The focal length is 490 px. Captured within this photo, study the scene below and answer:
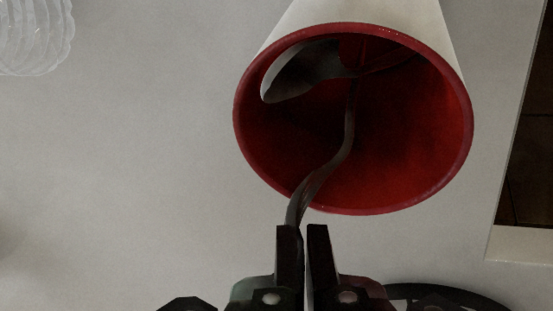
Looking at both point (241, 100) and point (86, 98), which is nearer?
point (241, 100)

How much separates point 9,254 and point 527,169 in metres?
0.517

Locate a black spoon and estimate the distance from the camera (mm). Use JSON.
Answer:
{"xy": [291, 81], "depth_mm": 185}

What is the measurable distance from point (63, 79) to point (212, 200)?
0.462ft

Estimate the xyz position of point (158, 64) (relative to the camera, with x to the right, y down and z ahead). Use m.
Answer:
(-0.076, -0.059, 0.317)

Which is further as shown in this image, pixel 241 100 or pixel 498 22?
pixel 498 22

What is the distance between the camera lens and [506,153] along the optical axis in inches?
11.99

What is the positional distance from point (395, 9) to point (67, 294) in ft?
1.653

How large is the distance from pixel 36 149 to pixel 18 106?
41 mm

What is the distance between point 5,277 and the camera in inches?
21.59

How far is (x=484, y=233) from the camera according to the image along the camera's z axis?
1.155ft

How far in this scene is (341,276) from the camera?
13.2 centimetres

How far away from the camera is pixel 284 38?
0.163 m

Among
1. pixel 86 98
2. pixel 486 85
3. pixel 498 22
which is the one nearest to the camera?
pixel 498 22

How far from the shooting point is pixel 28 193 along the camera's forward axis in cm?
43.7

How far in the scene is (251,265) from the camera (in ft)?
1.431

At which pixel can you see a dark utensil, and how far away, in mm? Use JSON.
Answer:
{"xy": [292, 216], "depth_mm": 160}

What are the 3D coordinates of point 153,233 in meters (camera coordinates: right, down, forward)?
(-0.109, 0.070, 0.437)

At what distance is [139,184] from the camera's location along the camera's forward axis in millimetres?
397
